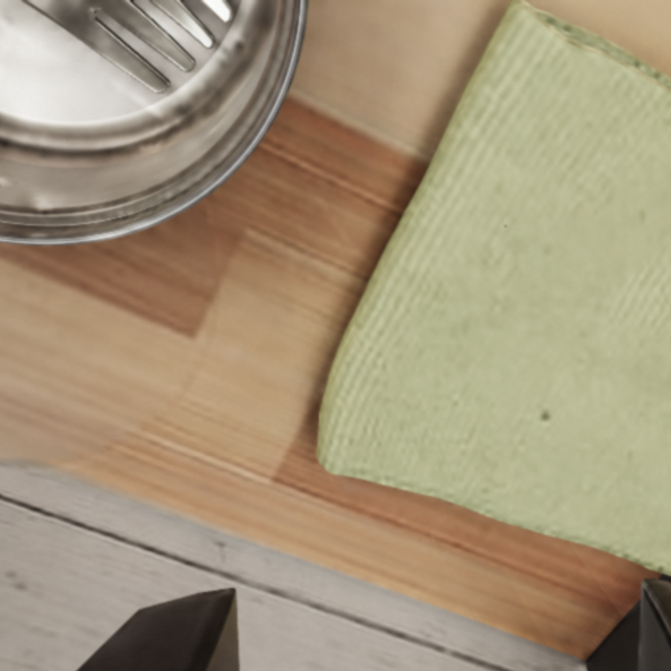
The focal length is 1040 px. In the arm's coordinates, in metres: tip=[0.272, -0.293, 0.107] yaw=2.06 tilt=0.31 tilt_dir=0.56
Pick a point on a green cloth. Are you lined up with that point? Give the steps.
Green cloth: at (546, 253)
Where the gripper would land: (424, 311)
Offset right in the picture ~ 0.024 m
Offset up in the picture ~ 0.012 m
Picture right, in the arm's axes = (cos(yaw), sin(yaw)) = (cos(2.06), sin(2.06)) = (-0.470, 0.883)
Picture up, in the arm's axes = (-sin(yaw), cos(yaw)) = (-0.883, -0.470)
Move = offset right * picture right + offset up * picture up = 0.024 * (-0.470, 0.883) + 0.012 * (-0.883, -0.470) = (-0.022, 0.016) m
Target = tip + move = (0.272, -0.293) + (-0.022, 0.016) = (0.250, -0.277) m
Length of the move = sqrt((-0.022)**2 + 0.016**2) = 0.027 m
Lined up (within 0.02 m)? 0.027 >= 0.02, so no
